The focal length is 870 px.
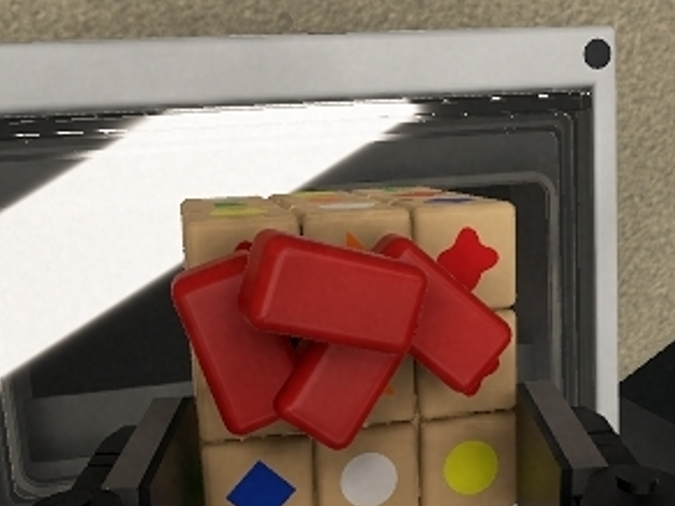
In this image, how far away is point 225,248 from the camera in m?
0.13

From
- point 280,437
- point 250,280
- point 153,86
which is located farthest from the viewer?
point 153,86

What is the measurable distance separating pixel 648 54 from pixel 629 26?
0.045 ft

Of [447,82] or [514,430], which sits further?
[447,82]

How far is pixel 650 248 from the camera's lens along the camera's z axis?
356mm

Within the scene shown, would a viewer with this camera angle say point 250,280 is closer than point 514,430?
Yes

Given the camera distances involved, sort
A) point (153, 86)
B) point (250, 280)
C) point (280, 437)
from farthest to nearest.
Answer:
1. point (153, 86)
2. point (280, 437)
3. point (250, 280)

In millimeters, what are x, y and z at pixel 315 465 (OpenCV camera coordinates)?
(-4, 35, 141)

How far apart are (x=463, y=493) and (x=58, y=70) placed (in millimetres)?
141

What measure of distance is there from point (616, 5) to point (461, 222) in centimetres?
23.9

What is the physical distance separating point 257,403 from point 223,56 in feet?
0.40

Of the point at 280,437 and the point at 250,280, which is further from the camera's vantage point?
the point at 280,437

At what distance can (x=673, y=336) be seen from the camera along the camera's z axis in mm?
365

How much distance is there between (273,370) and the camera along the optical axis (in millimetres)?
126

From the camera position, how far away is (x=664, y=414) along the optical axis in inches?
30.93

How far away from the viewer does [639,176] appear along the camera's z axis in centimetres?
35.2

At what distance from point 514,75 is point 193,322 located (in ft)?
0.48

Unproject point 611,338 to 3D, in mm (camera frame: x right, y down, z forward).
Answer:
(81, 25, 252)

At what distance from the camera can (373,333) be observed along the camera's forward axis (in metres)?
0.12

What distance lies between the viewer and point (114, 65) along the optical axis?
0.22 meters

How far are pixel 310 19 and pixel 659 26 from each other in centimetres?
14.1

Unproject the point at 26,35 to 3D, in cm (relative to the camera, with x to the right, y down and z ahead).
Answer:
(-10.5, -7.4, 30.2)

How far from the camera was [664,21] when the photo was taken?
1.135 ft
